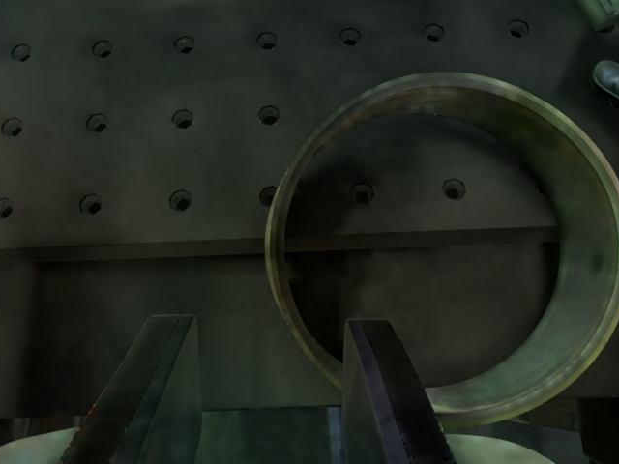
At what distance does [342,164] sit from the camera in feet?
0.496

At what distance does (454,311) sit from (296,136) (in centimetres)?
6.7

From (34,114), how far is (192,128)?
0.048 metres

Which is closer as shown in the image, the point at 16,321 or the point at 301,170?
the point at 301,170

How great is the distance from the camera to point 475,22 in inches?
6.47

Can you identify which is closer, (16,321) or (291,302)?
(291,302)

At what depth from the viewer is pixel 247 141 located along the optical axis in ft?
0.502

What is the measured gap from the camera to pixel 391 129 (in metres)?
0.154

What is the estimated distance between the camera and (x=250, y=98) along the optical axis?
15.7 cm

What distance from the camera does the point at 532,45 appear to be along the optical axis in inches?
6.38

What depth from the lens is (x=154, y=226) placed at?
0.146 meters

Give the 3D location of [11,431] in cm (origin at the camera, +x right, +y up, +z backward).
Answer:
(-10.5, -7.0, -18.3)

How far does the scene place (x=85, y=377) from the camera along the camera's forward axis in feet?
0.479

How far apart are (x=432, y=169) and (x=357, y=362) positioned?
90 millimetres

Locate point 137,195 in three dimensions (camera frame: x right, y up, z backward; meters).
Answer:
(-0.049, 0.010, -0.148)

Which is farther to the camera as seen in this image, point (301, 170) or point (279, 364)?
point (279, 364)

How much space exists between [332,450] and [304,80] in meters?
0.881
